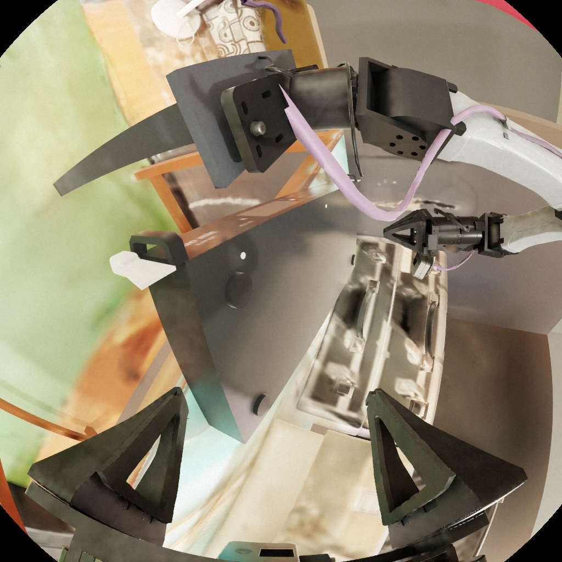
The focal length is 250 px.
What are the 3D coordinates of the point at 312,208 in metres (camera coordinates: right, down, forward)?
(0.032, -0.073, 0.240)

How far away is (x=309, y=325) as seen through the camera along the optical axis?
293 mm

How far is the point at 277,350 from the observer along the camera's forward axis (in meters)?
0.219

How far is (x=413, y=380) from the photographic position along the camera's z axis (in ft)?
1.380

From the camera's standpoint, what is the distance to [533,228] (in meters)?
0.244

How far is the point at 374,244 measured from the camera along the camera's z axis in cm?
68.3

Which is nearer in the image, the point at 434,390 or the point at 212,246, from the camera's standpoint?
the point at 212,246

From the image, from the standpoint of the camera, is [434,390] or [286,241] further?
[434,390]

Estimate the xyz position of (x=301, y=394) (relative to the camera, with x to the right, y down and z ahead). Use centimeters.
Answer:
(4.1, 23.4, 47.3)

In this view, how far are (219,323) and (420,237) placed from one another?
41.7 cm

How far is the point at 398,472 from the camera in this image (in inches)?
3.00

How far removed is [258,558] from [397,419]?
0.103m

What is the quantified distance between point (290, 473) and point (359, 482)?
12.3cm

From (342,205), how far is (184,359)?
29.8cm

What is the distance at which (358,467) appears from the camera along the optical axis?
23.3 cm

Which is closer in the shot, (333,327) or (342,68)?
(342,68)

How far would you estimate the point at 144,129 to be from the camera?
252 millimetres
